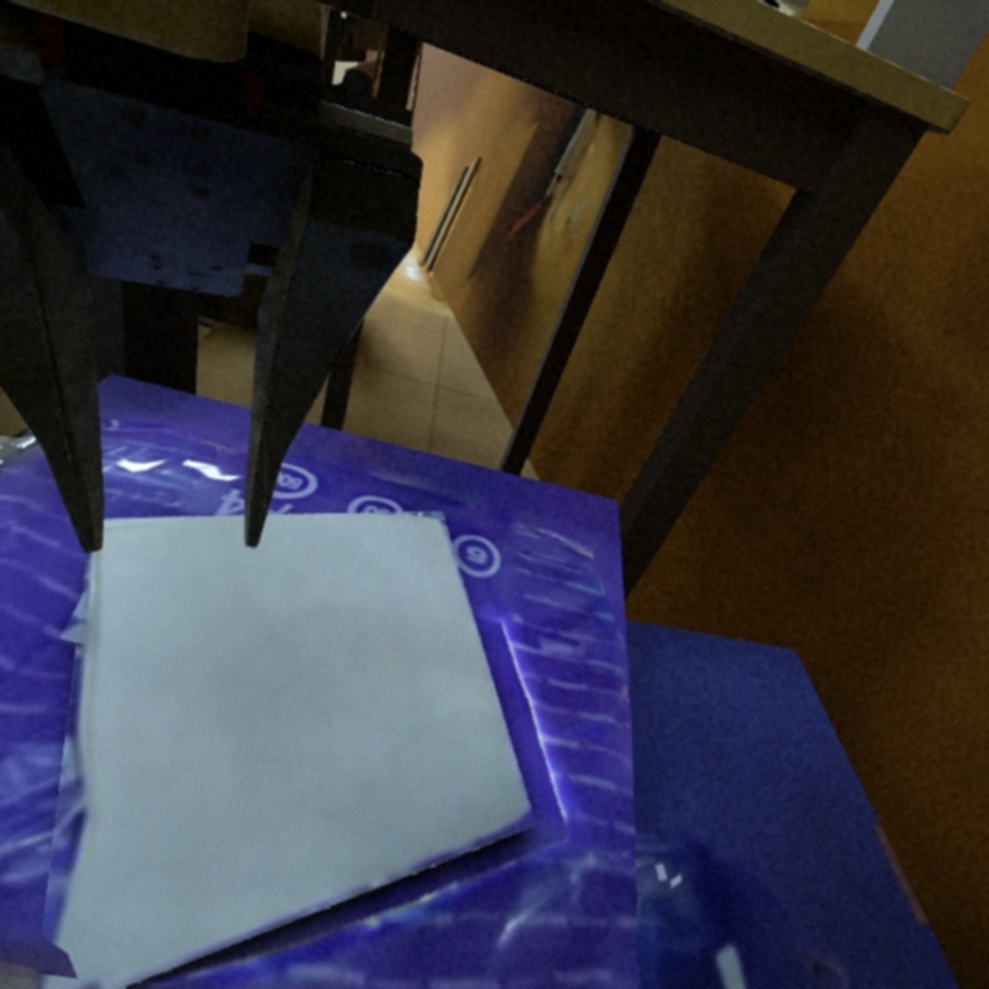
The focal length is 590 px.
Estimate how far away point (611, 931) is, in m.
0.27
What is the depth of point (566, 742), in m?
0.33
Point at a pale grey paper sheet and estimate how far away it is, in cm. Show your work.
Location: (292, 694)
Opposite edges: (63, 754), (511, 744)
Size in the image = √((511 - 63)² + (754 - 744)²) = 448 px
True size ≈ 19.2 cm
Distance = focal length × true size / size in the image = 590 × 19.2 / 448 = 25.3 cm
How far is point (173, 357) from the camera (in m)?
0.46
